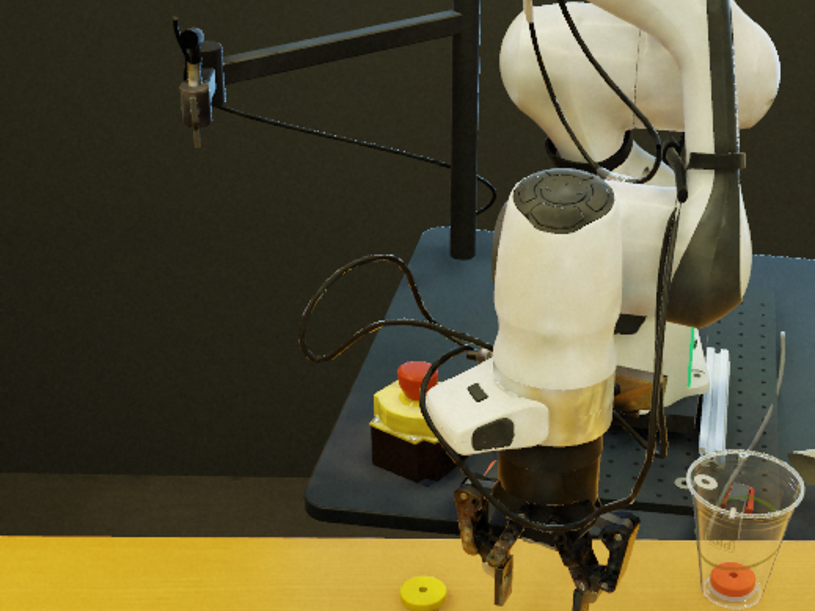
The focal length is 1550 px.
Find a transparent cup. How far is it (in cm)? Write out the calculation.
Location: (737, 487)
Endpoints: (740, 449), (760, 598)
Span in pixels = √((760 − 740)² + (598 − 449)²) = 150 px
Physical span ≈ 12.3 cm
Distance from the camera = focal length × physical span ÷ span in pixels = 1550 × 12.3 ÷ 150 = 127.1 cm
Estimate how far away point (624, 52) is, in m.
1.375
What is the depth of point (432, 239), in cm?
195.4
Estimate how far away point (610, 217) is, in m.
1.029
